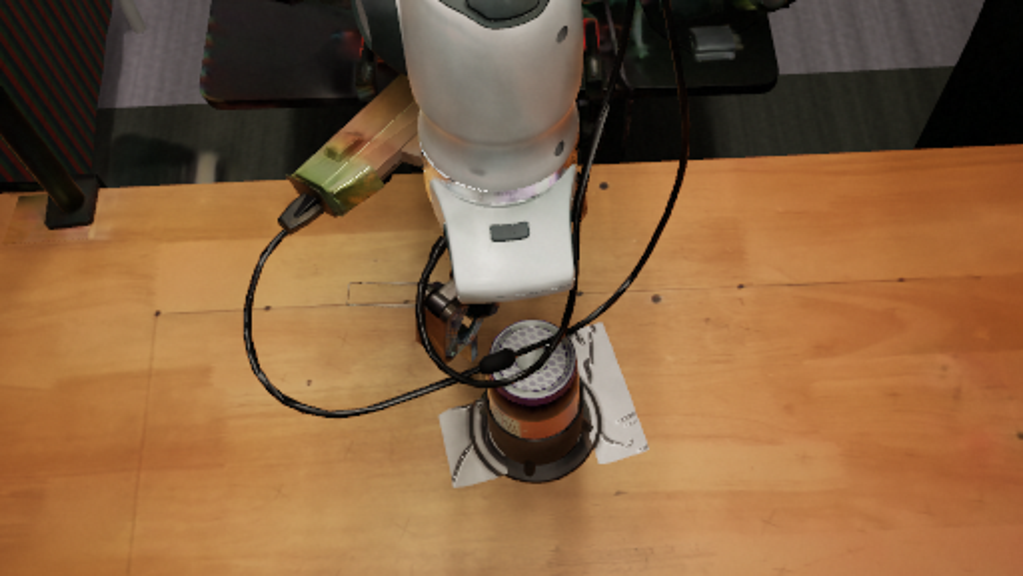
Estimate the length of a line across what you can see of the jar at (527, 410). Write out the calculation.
Real size ≈ 6.8 cm
Endpoints: (493, 417), (576, 401)
Size in pixels = √((576 − 493)² + (417 − 401)²) = 85 px
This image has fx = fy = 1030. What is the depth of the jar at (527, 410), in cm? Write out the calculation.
Depth = focal length × real size ÷ size in pixels = 1030 × 6.8 ÷ 85 = 82.4 cm
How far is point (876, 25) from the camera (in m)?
2.213
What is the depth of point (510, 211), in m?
0.550
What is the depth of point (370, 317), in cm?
94.2
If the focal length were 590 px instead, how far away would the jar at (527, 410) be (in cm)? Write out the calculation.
Depth = focal length × real size ÷ size in pixels = 590 × 6.8 ÷ 85 = 47.2 cm
